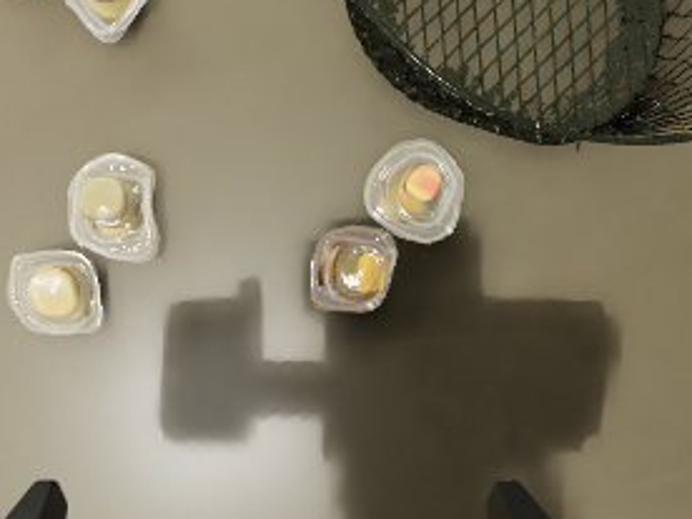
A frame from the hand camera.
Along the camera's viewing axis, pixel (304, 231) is 0.306 meters out.
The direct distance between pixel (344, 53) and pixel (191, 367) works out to 0.172 meters.
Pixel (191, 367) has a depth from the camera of 0.295 meters.
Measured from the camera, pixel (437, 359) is 0.309 meters away.
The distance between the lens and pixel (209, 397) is 0.295 meters.
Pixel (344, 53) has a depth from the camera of 0.314 meters.
